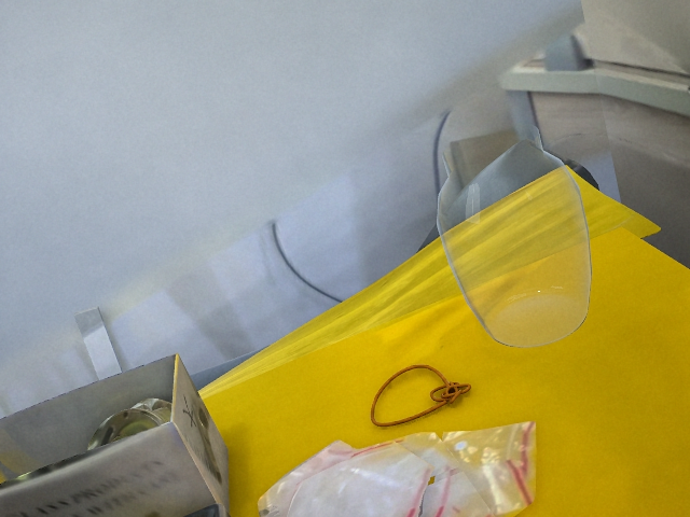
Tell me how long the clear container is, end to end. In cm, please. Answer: 18.9
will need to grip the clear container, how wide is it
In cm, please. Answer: 11.5
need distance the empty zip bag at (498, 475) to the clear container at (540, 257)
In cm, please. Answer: 17.0
